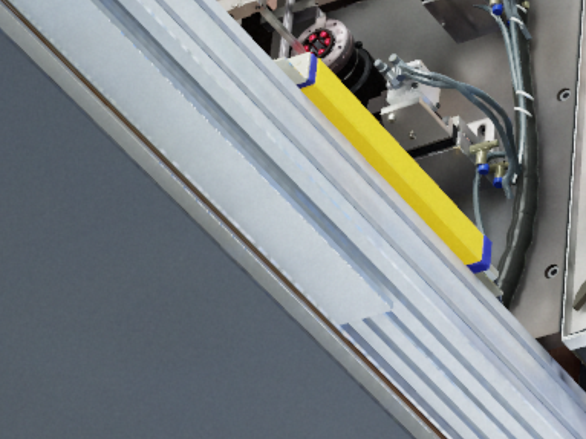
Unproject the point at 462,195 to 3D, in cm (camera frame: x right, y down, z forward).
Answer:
(15.0, -2.2, 345.0)

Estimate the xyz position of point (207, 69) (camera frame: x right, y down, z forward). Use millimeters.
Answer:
(-64, -112, 2922)

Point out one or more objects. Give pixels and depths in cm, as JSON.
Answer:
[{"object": "black cable harness", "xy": [516, 263], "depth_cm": 334.6}]

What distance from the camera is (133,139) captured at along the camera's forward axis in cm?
296.0

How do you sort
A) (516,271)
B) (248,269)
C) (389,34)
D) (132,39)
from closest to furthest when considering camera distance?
(132,39)
(248,269)
(516,271)
(389,34)

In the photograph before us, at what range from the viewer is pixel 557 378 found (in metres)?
3.306

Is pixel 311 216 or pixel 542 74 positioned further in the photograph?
pixel 542 74

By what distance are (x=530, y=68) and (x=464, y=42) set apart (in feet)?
0.300

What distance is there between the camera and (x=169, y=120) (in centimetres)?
295.2

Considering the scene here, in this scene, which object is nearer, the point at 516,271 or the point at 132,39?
the point at 132,39

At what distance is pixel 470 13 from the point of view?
3530 mm

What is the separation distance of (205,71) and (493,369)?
1.422ft

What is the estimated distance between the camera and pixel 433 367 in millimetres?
3199

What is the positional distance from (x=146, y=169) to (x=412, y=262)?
0.861ft

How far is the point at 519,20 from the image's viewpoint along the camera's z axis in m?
3.504

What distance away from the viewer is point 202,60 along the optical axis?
2.919m

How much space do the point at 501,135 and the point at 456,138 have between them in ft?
0.163

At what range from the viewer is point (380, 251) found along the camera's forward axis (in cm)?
308.7
